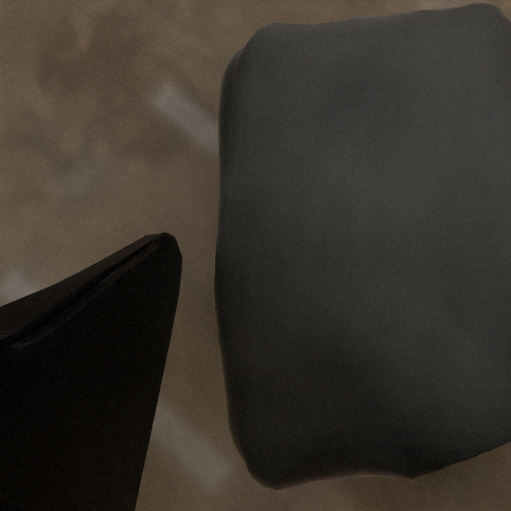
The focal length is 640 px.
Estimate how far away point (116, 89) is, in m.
0.279
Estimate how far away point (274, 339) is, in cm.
12.5
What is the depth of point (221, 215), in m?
0.135
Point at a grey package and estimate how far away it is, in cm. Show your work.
Pixel: (339, 211)
Endpoints: (352, 17), (408, 480)
Apparent size = √((408 − 352)² + (480 − 17)²) = 466 px
True size ≈ 9.7 cm
Depth = focal length × true size ÷ apparent size = 640 × 9.7 ÷ 466 = 13.3 cm
